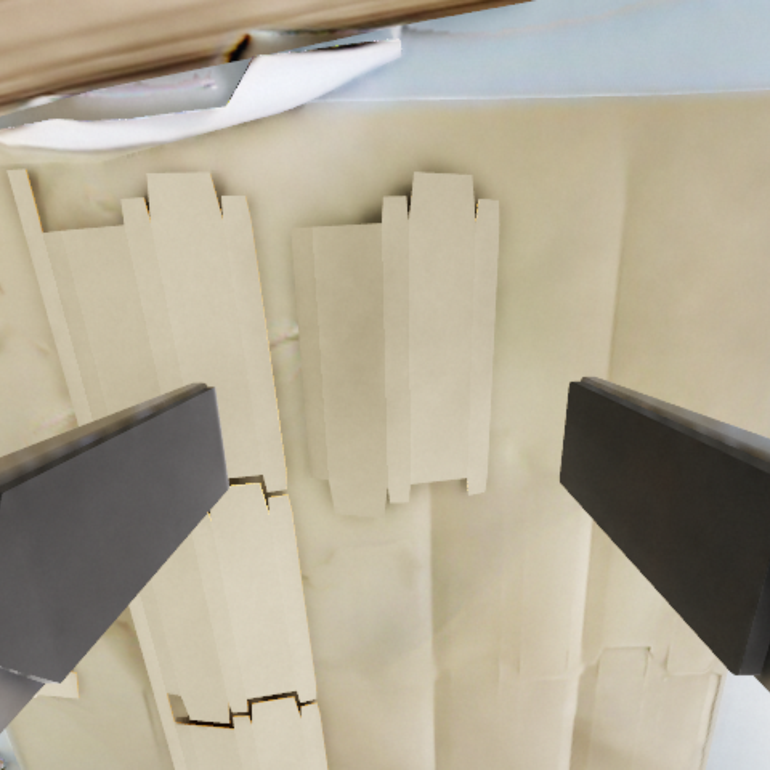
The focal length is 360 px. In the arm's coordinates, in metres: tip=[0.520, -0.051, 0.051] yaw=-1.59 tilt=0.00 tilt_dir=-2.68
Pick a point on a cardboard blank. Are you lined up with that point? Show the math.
Cardboard blank: pixel (377, 308)
Spot straight below the gripper: (394, 385)
Gap right in the picture ≈ -0.006 m
Gap up in the picture ≈ 0.031 m
Picture right, in the arm's axes = (cos(yaw), sin(yaw)) = (cos(-1.59), sin(-1.59)) = (-0.019, -1.000)
Picture up, in the arm's axes = (-sin(yaw), cos(yaw)) = (1.000, -0.019)
Move = gap right · picture right + gap up · picture up = -0.006 · (-0.019, -1.000) + 0.031 · (1.000, -0.019) = (0.031, 0.005) m
Target = tip + move = (0.520, -0.051) + (0.031, 0.005) = (0.551, -0.046) m
Length of the move = √(0.031² + 0.005²) = 0.031 m
Lined up (within 0.02 m)? 0.031 ≥ 0.02, so no
